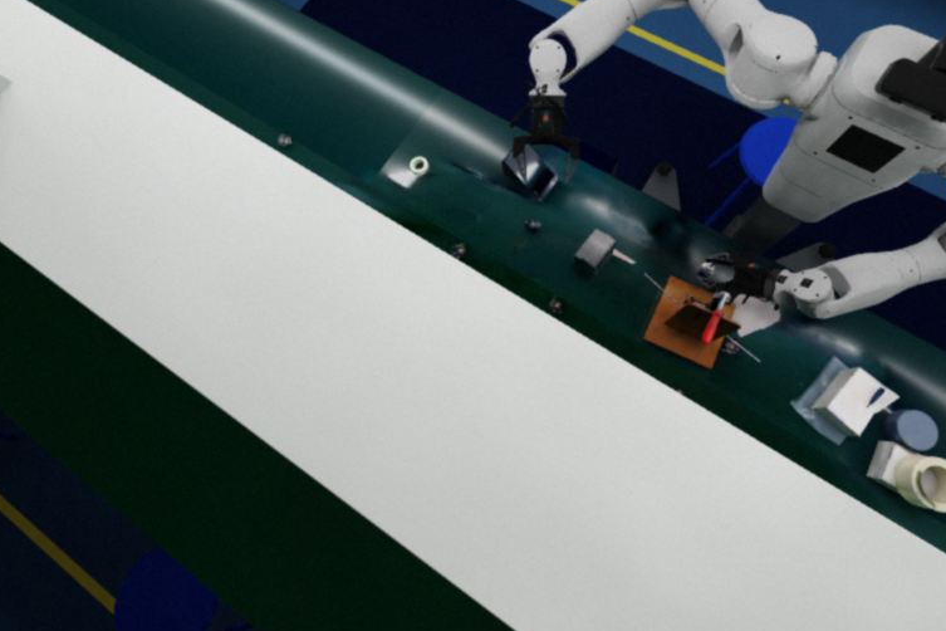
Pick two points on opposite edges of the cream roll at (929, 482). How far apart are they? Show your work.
Actual size ~ 10.6 cm
Edge pixels: (925, 507), (935, 457)
Size in pixels = sqrt((935 - 925)**2 + (507 - 457)**2) = 51 px
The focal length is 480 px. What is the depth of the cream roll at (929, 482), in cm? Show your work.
Distance from the camera = focal length * actual size / size in pixels = 480 * 10.6 / 51 = 99.8 cm
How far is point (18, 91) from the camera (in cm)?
89.7
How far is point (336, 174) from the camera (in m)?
1.428
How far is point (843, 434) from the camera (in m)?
1.158
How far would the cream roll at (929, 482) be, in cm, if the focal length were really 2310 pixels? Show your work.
Distance from the camera = focal length * actual size / size in pixels = 2310 * 10.6 / 51 = 480.1 cm
